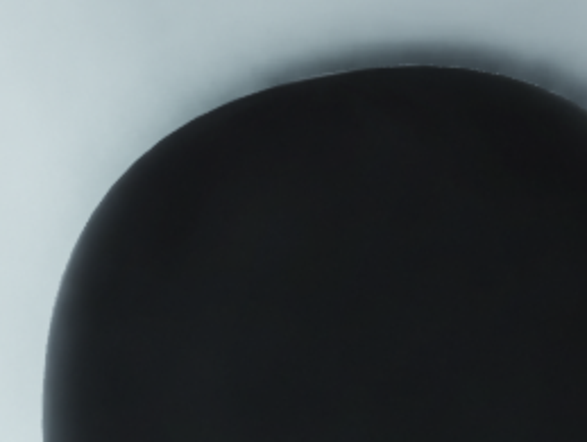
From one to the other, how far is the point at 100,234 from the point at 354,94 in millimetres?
23

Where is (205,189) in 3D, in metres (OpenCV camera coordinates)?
(-0.007, -0.002, 0.078)

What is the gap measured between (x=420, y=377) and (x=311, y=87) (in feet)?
0.08

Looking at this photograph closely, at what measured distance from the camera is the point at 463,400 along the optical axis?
0.08 metres

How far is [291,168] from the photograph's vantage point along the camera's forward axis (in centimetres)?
7.7

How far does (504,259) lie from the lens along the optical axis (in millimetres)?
75

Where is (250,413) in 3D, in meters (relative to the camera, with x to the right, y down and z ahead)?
(-0.003, 0.015, 0.077)

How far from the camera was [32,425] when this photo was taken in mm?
122

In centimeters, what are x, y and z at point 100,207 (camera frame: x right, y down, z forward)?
(-1.6, -0.1, 8.6)

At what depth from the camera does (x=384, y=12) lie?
8.3cm

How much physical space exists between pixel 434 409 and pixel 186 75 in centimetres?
3.5

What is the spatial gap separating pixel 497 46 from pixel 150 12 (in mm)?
29

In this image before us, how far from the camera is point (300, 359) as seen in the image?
0.08 metres

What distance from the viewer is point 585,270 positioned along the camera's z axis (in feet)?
0.25

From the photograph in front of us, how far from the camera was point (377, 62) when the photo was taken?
86mm

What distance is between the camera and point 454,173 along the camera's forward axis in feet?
0.25

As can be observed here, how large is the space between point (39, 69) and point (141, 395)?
0.097 ft
